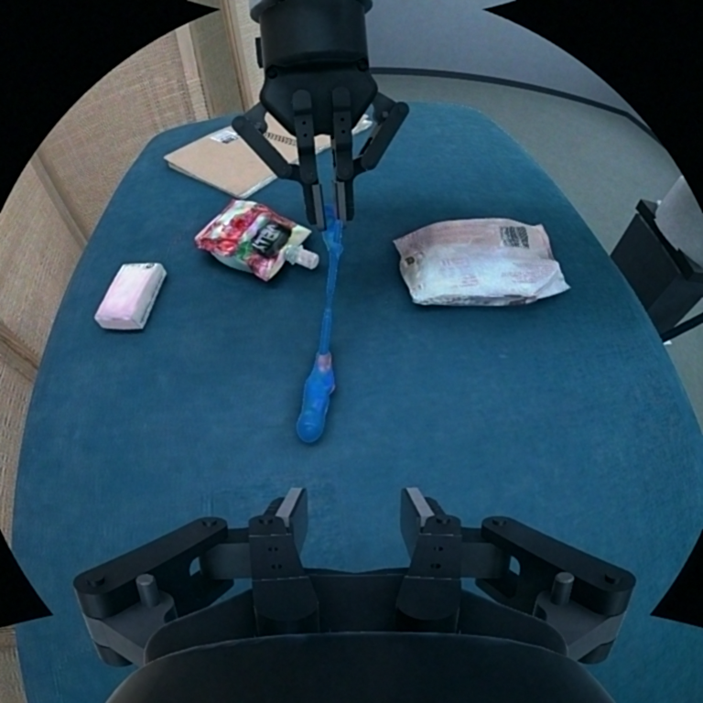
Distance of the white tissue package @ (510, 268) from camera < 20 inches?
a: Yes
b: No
a

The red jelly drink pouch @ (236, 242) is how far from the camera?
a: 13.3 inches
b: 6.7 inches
a

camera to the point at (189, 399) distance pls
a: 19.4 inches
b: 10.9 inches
b

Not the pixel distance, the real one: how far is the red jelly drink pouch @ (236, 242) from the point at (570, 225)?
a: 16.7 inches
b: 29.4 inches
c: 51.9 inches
a

